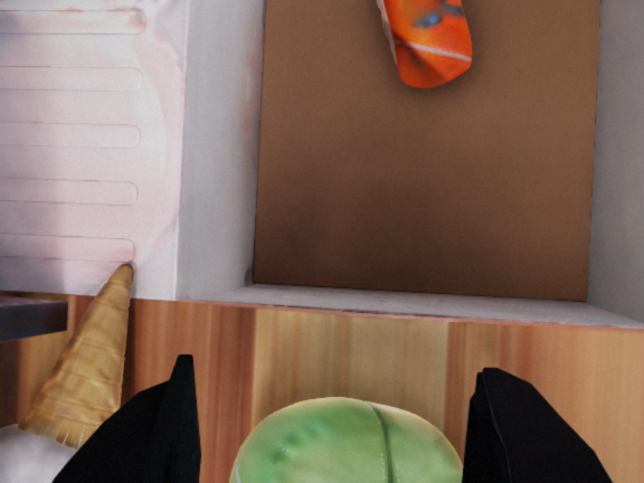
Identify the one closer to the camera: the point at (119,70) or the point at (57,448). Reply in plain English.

In this photo, of the point at (119,70) and the point at (57,448), the one closer to the camera is the point at (57,448).

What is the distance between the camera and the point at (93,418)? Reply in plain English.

In camera coordinates, the point at (93,418) has a depth of 0.201 m.

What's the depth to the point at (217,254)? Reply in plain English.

From the lens, the point at (217,254) is about 0.266 m away.

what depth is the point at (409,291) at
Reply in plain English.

In this image, the depth of the point at (409,291) is roughly 0.312 m.

